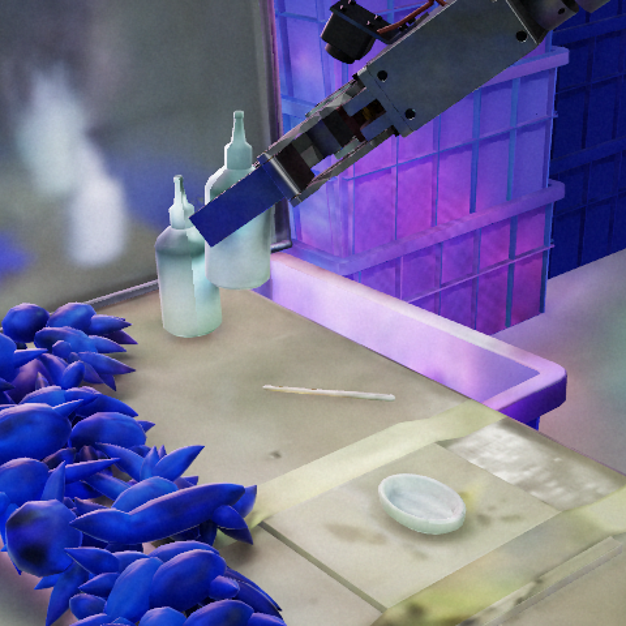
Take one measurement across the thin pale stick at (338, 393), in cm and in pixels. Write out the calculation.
Physical size ~ 7.5 cm
Endpoints: (263, 387), (394, 398)
Size in the image = sqrt((394 - 263)**2 + (398 - 387)**2) = 131 px
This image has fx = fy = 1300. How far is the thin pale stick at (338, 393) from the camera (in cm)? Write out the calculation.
Depth = focal length * physical size / size in the image = 1300 * 7.5 / 131 = 74.4 cm
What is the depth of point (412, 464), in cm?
64.0
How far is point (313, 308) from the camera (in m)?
1.416
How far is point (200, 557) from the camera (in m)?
0.502
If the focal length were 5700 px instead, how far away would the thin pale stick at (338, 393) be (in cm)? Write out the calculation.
Depth = focal length * physical size / size in the image = 5700 * 7.5 / 131 = 326.3 cm
